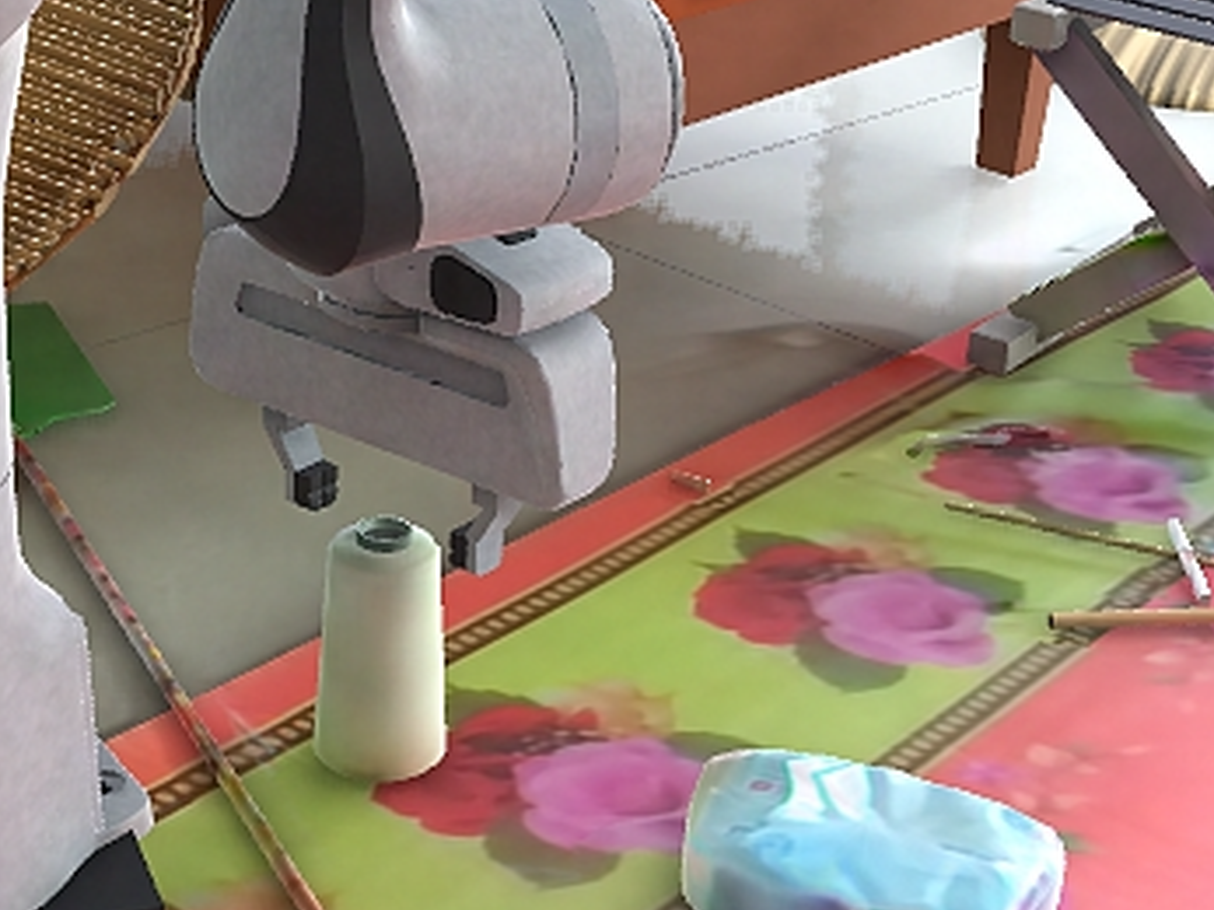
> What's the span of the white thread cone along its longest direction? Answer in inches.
Around 4.5 inches
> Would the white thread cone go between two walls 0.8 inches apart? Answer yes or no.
No
